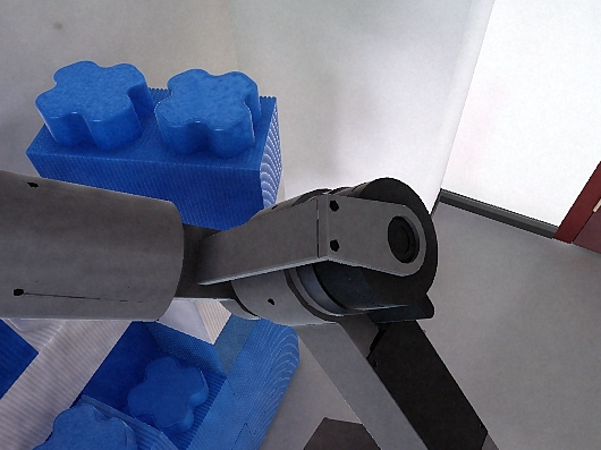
1. What's the camera's distance to the spot at pixel <352, 313>?
9.9 inches.
2. Along the viewing direction, how far away is the spot at pixel <43, 449>?
27.9 inches.
3. What's the range from the camera to the spot at pixel <0, 262>?
8.6 inches.
4. Let me know the depth of the spot at pixel <366, 234>.
8.6 inches.
5. How far does the spot at pixel <440, 395> lie from the point of view of this shot?
12.0 inches.
6. Give me the depth of the spot at pixel <78, 305>.
9.6 inches.
